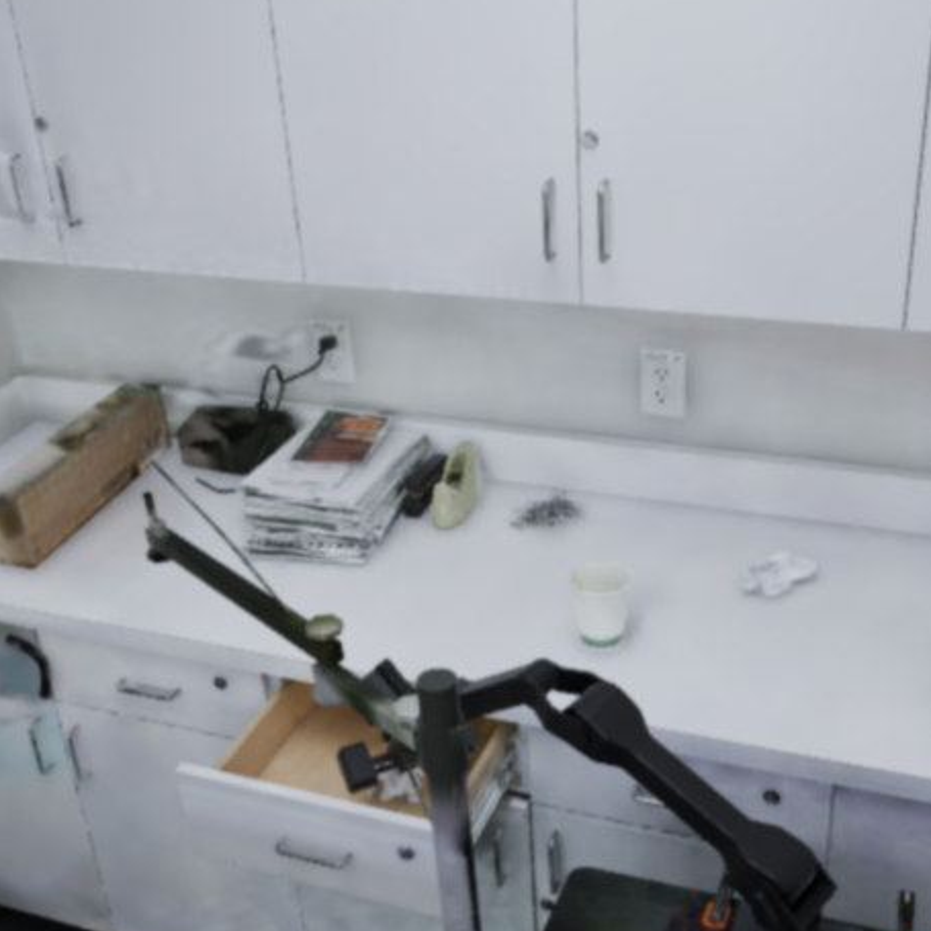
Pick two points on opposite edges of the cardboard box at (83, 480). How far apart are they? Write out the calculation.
Real size ~ 15.4 cm
Edges: (47, 439), (105, 505)
Apparent size = sqrt((105 - 47)**2 + (505 - 439)**2) = 88 px
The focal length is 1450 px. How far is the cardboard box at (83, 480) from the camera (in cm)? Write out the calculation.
Depth = focal length * real size / apparent size = 1450 * 15.4 / 88 = 253.8 cm
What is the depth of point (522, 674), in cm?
167.6
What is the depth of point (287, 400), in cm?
266.5
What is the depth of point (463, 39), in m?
1.853
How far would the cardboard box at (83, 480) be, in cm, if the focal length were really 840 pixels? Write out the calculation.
Depth = focal length * real size / apparent size = 840 * 15.4 / 88 = 147.0 cm
